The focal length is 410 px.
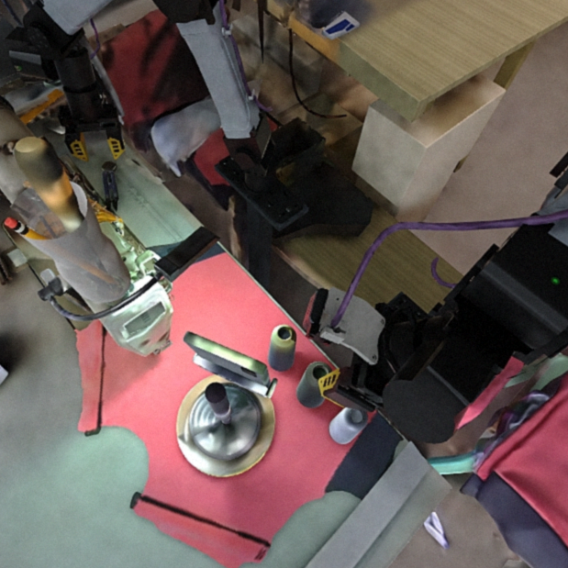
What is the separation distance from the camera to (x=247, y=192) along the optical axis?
83.8 cm

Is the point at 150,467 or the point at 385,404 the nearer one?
the point at 385,404

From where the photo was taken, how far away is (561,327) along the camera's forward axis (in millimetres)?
283

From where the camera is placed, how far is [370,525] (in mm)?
570

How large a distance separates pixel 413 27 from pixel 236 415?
1036mm

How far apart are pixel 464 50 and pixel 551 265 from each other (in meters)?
0.95

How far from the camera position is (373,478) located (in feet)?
1.98

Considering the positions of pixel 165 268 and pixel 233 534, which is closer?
pixel 165 268

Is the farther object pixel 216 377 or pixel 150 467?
pixel 216 377

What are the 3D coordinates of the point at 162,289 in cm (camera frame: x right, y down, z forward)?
(-14.8, 0.7, 50.5)

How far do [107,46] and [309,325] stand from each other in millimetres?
1292

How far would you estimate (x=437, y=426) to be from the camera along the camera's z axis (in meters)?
0.30

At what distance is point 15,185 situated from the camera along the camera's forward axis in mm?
559

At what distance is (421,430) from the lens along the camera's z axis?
0.31 metres

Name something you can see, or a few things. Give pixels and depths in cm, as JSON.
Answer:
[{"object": "long grey strip", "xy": [413, 463], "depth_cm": 61.5}, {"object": "black rectangular box", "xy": [203, 235], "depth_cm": 47.5}, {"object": "grey round disc", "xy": [242, 436], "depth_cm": 60.2}, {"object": "thread snips", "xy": [107, 185], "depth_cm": 82.4}, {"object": "phone", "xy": [217, 350], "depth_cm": 37.0}]

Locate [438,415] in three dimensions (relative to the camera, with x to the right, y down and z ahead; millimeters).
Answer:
(110, 94, 294)

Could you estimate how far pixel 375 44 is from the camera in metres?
1.01

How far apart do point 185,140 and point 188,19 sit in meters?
0.81
